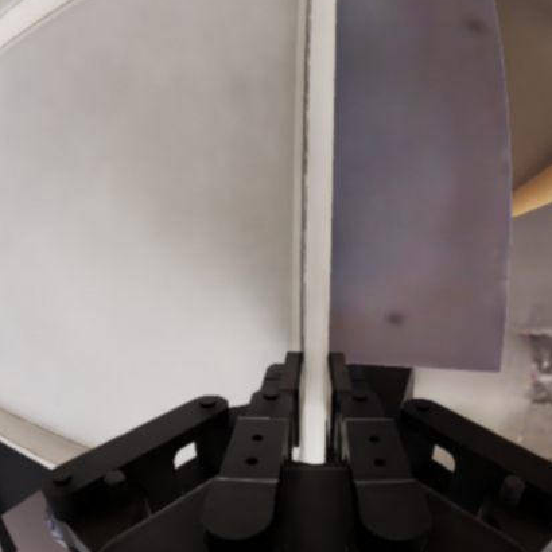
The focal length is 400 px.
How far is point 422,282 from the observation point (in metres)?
0.192

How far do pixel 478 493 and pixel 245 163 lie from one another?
0.499 ft

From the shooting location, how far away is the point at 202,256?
0.187 metres

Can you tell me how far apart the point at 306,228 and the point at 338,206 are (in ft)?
0.227

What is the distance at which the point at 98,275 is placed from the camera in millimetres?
218

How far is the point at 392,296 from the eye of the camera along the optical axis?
19.9cm

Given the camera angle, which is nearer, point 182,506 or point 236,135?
point 182,506

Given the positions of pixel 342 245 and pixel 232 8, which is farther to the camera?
pixel 342 245

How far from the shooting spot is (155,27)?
0.179 m

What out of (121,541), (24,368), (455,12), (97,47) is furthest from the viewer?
(24,368)

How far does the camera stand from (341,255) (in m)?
0.207

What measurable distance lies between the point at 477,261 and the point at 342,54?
12.9 cm

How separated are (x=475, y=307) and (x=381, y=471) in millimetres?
141

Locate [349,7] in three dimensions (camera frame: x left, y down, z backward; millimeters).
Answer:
(-34, -149, -182)

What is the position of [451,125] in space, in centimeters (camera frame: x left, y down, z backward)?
(-8.3, -7.7, -17.4)

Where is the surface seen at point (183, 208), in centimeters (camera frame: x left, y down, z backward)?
(4.4, -3.3, -18.7)

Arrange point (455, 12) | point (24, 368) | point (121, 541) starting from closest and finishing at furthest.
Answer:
point (121, 541) → point (455, 12) → point (24, 368)

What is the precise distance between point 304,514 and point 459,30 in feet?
0.711

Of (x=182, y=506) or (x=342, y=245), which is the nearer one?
(x=182, y=506)

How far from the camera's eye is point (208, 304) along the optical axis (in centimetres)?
19.0

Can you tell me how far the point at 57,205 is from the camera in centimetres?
22.5

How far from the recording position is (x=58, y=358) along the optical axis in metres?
0.250

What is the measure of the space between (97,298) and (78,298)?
1.9cm
